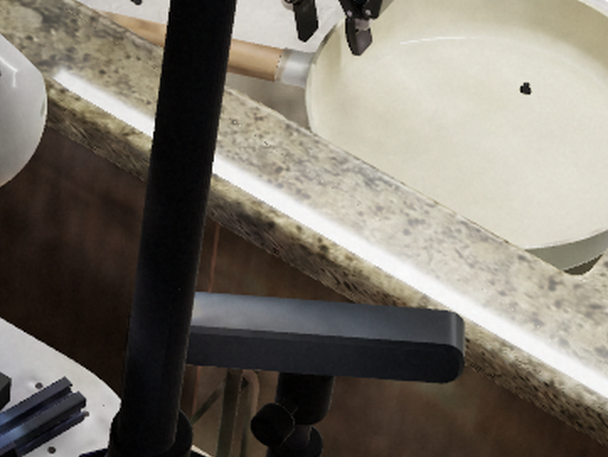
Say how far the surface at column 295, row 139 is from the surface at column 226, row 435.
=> About 0.26m
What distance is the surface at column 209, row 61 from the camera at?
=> About 2.11m
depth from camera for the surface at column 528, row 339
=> About 2.82m
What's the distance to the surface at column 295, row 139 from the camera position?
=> About 2.91m
